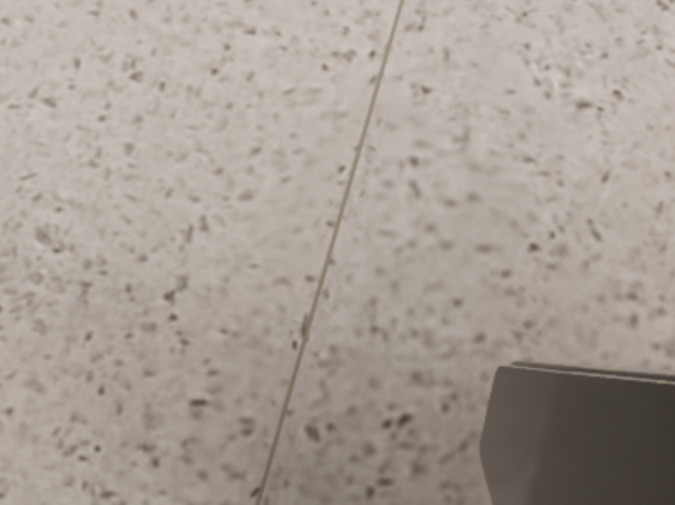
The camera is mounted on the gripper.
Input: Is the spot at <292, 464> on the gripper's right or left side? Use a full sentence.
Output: The spot at <292, 464> is positioned to the gripper's right.
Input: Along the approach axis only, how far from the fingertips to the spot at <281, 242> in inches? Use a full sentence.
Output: Ignoring sideways offset, the spot at <281, 242> is ahead of the fingertips along the tool axis by 4.4 inches.
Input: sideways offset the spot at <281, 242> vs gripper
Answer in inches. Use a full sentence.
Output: Measured left/right from the fingertips, the spot at <281, 242> sits 1.2 inches to the right.
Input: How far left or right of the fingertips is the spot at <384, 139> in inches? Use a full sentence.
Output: The horizontal offset in the image from the tool tip to the spot at <384, 139> is 2.1 inches to the right.
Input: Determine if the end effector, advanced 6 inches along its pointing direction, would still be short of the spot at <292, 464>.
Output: no
